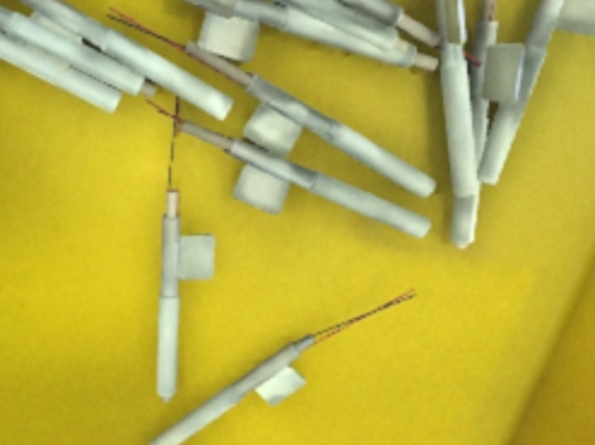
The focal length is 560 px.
Give the depth of the spot at 408,140 relative to the camera.
[a] 5.2 in [b] 3.0 in
[a] 5.2 in
Give the depth of the spot at 218,371 relative to the camera.
[a] 8.4 in [b] 5.7 in [c] 3.8 in
[b] 5.7 in
Give the depth of the tagged rod near 196,263 relative to the camera.
[a] 5.1 in [b] 2.4 in
[a] 5.1 in
